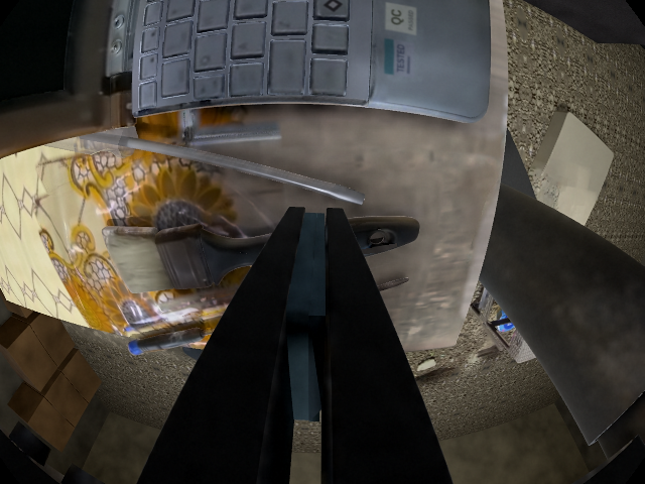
What's the depth to the paintbrush located at (138, 246)? Reply in plain English.
I'd estimate 14.2 centimetres.

How long would a straight line from the clear handled screwdriver located at (127, 138) to the paintbrush located at (138, 246) be? Reply in plain English.
They're about 6.8 centimetres apart.

How far is point (89, 70) away from the grey laptop keyboard located at (280, 68)? Reply in plain English.
approx 9.7 centimetres

Along the viewing direction, how far away is the clear handled screwdriver located at (127, 138)? Reply in plain English.
The depth is 11.0 centimetres.

How far from point (393, 477) is point (295, 40)? Reply in plain English.
My estimate is 12.3 centimetres.

From the camera, how far is point (204, 260)? Reply in plain English.
Maybe 14.5 centimetres.

For this image, determine the depth of point (245, 380). Reply in plain English.
The depth is 2.1 centimetres.

Point (160, 276) and the grey laptop keyboard located at (280, 68): which is further from the camera? Reply in plain English.
Point (160, 276), by depth.

